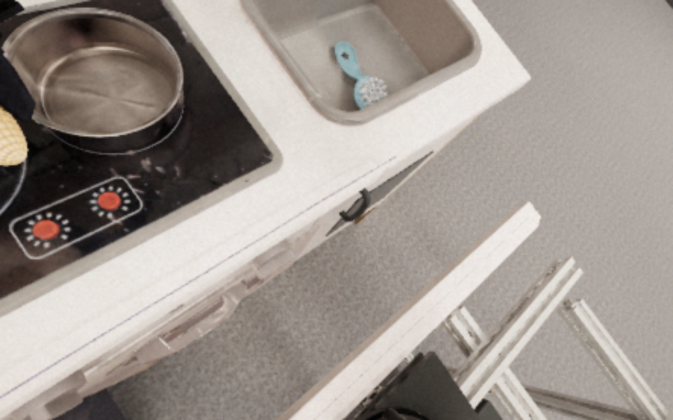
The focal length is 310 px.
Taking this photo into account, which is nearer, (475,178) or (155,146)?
(155,146)

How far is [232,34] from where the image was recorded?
29.1 cm

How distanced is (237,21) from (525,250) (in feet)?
3.859

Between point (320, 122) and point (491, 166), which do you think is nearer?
point (320, 122)

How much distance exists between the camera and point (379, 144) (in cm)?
29.3

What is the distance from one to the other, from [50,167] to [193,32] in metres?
0.152

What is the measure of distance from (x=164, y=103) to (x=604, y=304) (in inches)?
59.82

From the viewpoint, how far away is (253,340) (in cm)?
78.1

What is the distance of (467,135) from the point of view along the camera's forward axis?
3.981ft

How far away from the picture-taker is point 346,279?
2.939ft

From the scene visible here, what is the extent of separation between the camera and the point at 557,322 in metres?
1.035

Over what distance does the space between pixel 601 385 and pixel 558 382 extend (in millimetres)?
190

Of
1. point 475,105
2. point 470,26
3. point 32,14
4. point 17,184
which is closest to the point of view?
point 17,184

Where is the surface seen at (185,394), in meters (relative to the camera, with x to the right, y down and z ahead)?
(-0.350, 0.437, 0.706)

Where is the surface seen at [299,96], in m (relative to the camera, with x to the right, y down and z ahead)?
(-0.032, -0.101, 0.287)

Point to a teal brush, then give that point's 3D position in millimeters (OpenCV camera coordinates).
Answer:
[361, 93], at (32, -135, 369)

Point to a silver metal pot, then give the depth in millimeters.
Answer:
[122,103], 238 millimeters

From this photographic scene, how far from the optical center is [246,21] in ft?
0.982

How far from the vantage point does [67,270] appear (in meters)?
0.194
